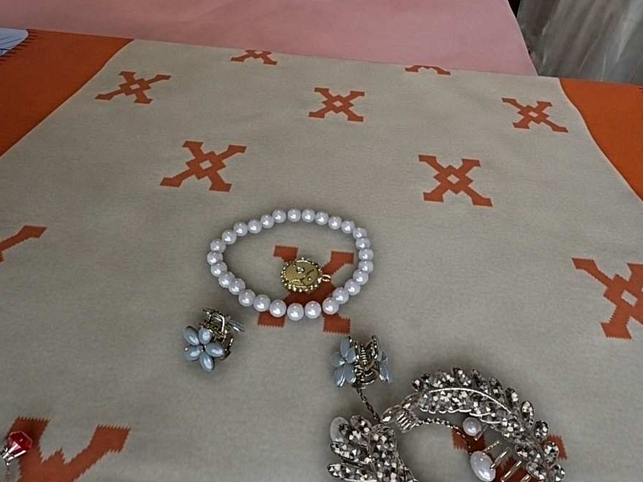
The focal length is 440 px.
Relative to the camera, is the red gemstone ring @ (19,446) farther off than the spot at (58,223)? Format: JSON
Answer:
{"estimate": false}
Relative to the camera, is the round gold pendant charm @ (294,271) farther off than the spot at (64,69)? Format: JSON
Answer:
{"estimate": false}
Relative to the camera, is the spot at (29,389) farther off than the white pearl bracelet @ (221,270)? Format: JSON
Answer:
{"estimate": false}
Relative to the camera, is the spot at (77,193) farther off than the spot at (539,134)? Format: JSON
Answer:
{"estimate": false}
